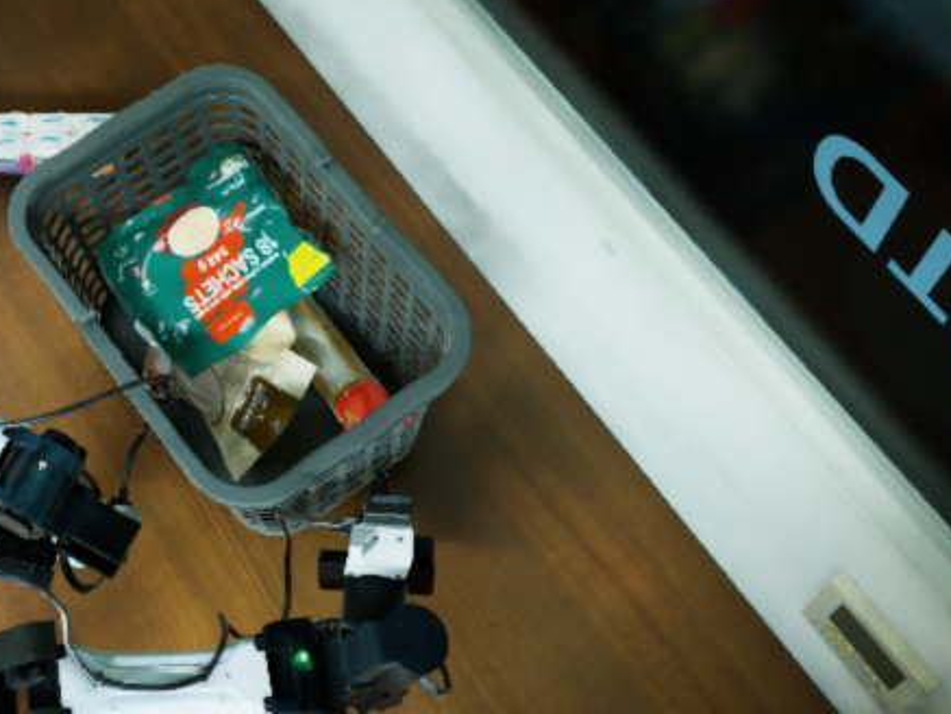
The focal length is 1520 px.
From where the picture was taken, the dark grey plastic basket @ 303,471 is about 4.5 feet away.
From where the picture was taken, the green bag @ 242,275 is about 5.1 feet away.
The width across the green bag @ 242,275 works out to 0.6 feet.
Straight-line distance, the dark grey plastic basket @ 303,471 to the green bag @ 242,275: 0.9 feet.
